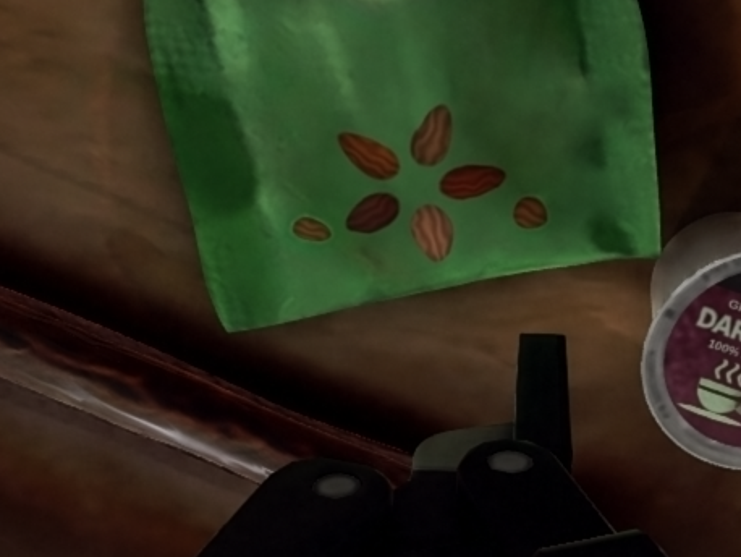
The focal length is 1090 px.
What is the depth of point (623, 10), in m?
0.226
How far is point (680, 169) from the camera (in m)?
0.254
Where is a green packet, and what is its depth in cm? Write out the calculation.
Pixel: (403, 141)
Edge pixels: (171, 148), (643, 30)
Size in the image = √((643 - 171)² + (148 - 30)²) = 487 px
Physical size ≈ 10.5 cm
Depth = focal length · physical size / size in the image = 1090 · 10.5 / 487 = 23.5 cm
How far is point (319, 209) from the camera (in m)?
0.238
